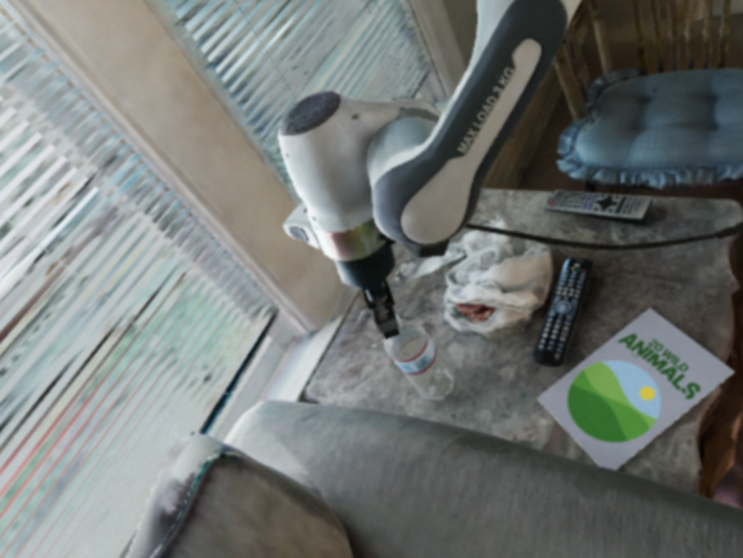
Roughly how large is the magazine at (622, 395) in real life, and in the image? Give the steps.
Real span ≈ 22.8 cm
Edge pixels: (572, 437), (691, 339)
Span in the image = √((691 - 572)² + (437 - 339)²) = 154 px
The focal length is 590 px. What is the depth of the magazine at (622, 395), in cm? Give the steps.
Distance from the camera = focal length × real span / span in the image = 590 × 22.8 / 154 = 87.4 cm
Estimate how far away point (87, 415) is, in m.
0.83
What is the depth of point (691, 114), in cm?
130.4
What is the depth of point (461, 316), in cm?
98.4
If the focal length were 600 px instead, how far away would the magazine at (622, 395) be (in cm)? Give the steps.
Distance from the camera = focal length × real span / span in the image = 600 × 22.8 / 154 = 88.8 cm
